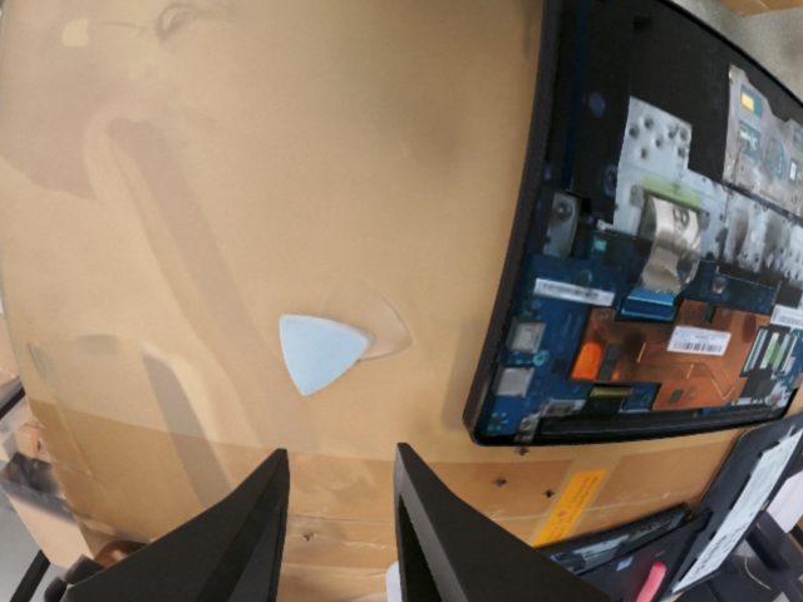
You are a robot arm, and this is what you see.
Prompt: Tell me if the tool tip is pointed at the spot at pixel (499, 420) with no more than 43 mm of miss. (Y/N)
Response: N

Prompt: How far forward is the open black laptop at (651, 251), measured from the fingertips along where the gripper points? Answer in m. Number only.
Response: 0.043

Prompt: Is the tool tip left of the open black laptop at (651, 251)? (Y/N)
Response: Y

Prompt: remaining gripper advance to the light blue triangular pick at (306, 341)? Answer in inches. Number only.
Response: 2.3

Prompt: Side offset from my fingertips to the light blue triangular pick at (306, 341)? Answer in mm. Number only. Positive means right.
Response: -15

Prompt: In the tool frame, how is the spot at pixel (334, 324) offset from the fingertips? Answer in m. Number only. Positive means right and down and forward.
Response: (-0.004, -0.017, 0.058)

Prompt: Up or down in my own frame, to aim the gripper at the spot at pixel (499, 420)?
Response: down

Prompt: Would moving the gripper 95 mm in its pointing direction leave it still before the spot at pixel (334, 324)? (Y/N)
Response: N

